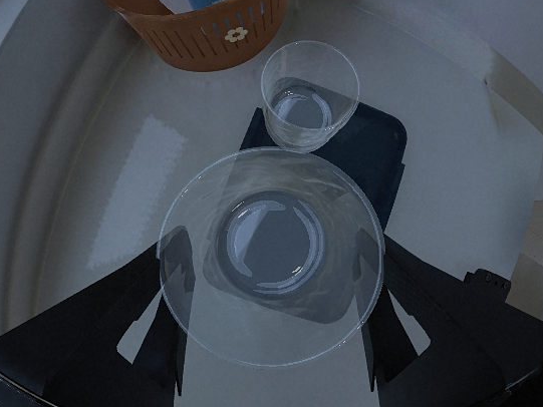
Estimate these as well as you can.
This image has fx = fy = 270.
In the end effector frame, what up/down move lines me up with the orange plastic basket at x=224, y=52? 4.7 centimetres up.
Sideways distance, fingertips to the orange plastic basket? 4.2 centimetres to the left.
How far does the TCP still need to travel forward to reach the level of the orange plastic basket? 19.2 centimetres.
